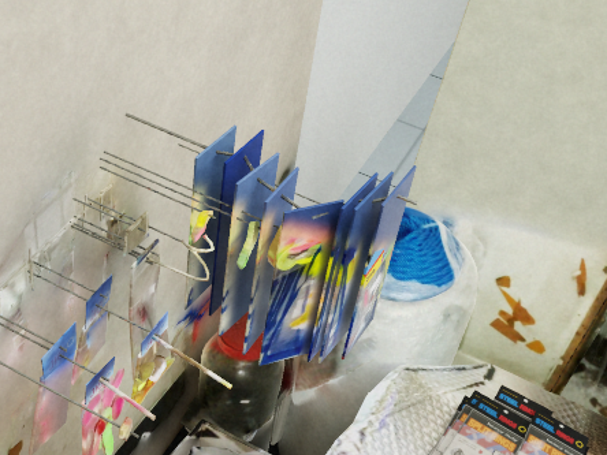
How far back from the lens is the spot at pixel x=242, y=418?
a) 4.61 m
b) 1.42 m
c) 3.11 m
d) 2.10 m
b)
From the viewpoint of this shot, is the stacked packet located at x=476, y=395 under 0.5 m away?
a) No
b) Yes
a)
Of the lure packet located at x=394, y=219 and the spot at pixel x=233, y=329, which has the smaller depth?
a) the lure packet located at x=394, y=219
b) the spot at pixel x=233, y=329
a)
